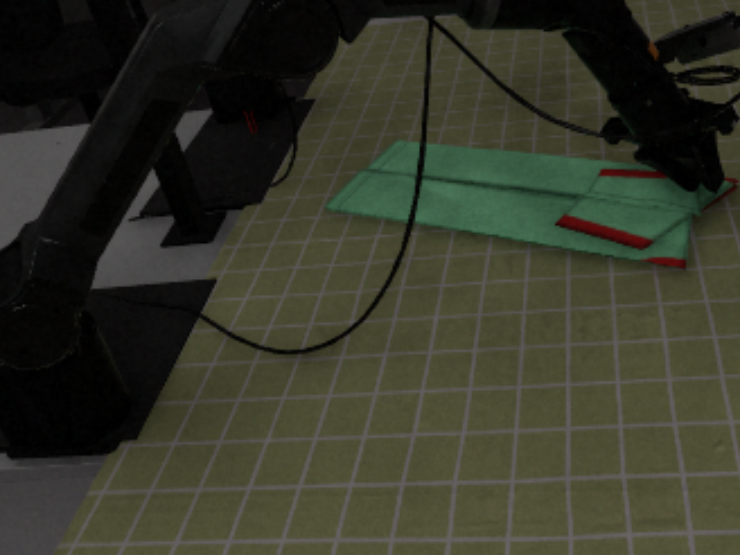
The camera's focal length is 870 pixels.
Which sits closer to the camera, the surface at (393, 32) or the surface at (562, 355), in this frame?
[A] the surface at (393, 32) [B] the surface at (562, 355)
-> [B] the surface at (562, 355)
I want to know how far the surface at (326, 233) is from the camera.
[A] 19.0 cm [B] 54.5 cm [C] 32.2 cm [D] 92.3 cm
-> [D] 92.3 cm
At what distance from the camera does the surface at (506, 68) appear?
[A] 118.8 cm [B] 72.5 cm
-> [A] 118.8 cm
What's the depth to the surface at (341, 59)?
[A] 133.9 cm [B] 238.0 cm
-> [A] 133.9 cm
